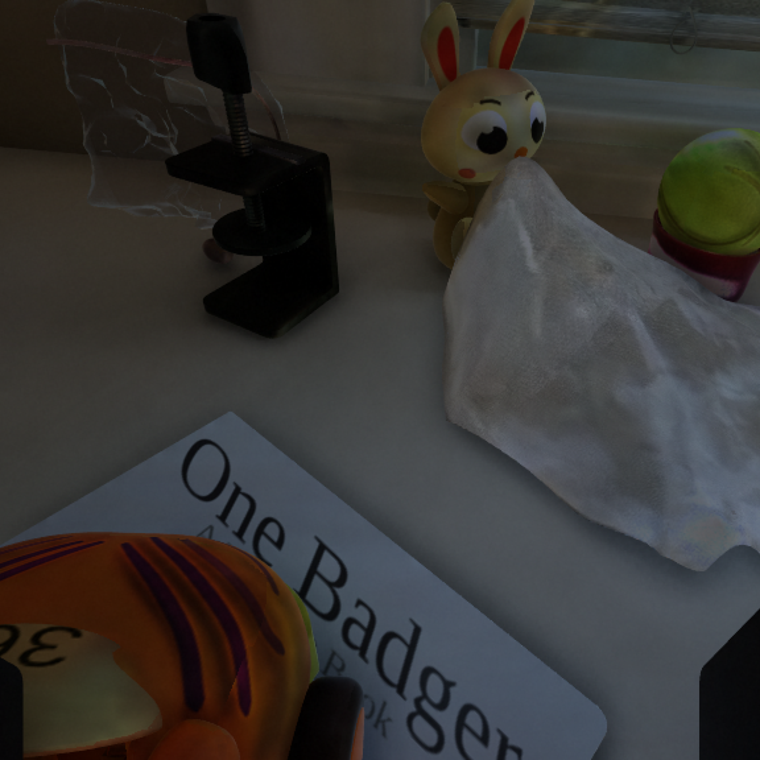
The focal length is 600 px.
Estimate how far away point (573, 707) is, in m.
0.148
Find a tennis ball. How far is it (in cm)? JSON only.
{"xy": [714, 181], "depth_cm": 26.8}
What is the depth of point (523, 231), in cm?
25.8
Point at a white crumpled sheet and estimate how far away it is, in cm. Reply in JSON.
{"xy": [686, 438], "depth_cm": 21.6}
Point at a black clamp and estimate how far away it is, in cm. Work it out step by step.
Position in the image: (267, 172)
Edge pixels: (206, 13), (292, 328)
Apparent span = sqrt((292 - 206)^2 + (328 - 13)^2) = 327 px
Actual span ≈ 12.8 cm
Depth = focal length * actual span / apparent span = 600 * 12.8 / 327 = 23.5 cm
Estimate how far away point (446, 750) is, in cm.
14.0
